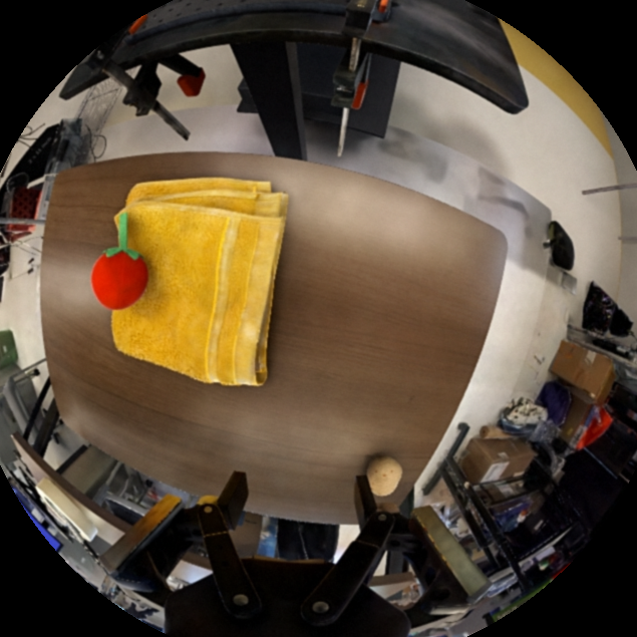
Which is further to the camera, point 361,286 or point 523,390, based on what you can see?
point 523,390

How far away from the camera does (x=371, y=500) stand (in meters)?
0.101

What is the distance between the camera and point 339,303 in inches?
8.25

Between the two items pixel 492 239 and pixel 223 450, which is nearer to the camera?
pixel 492 239

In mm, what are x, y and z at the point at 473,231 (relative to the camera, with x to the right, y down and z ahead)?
(155, -87, 196)

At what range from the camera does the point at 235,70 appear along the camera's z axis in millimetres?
678

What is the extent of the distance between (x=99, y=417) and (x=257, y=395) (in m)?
0.283

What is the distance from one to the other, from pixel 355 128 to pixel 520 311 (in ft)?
3.692

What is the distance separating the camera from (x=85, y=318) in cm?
20.8

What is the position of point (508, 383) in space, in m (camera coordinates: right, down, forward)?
(1.047, 0.360, 1.014)

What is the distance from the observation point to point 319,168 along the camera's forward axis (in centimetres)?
18.4

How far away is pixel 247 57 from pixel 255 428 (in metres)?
0.473

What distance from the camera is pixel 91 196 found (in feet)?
0.579

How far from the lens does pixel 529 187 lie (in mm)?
793

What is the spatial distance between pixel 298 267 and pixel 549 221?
5.008 feet

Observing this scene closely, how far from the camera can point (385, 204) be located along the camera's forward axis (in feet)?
0.629

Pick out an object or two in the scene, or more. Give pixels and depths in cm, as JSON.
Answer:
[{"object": "red tomato", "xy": [108, 283], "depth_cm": 13.1}, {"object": "beige potato", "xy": [381, 482], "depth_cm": 21.6}, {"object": "yellow towel", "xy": [182, 247], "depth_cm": 17.3}]

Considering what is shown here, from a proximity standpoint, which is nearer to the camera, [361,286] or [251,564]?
[251,564]
